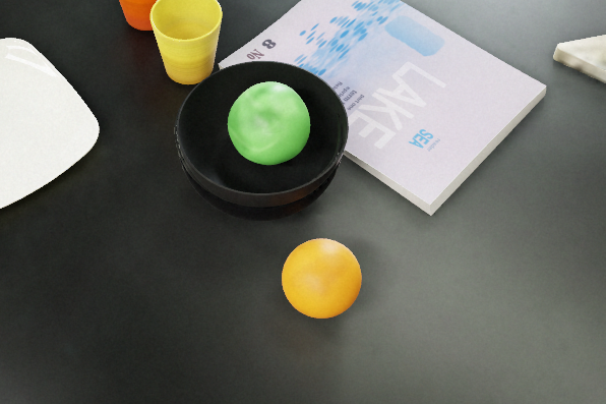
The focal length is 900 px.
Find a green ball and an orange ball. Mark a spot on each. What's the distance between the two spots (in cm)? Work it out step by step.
Green ball: at (266, 113), depth ≈ 85.0 cm
Orange ball: at (316, 267), depth ≈ 81.0 cm
Difference in the image plane ≈ 14.8 cm
Depth difference = 85.0 − 81.0 = 4.0 cm
Straight-line distance = √(difference in the image plane² + depth difference²) = √(14.8² + 4.0²) = 15.3 cm
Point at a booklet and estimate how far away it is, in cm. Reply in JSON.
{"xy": [409, 106], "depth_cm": 98.6}
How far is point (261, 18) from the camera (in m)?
1.080
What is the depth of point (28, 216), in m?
0.935
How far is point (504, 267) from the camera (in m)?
0.888
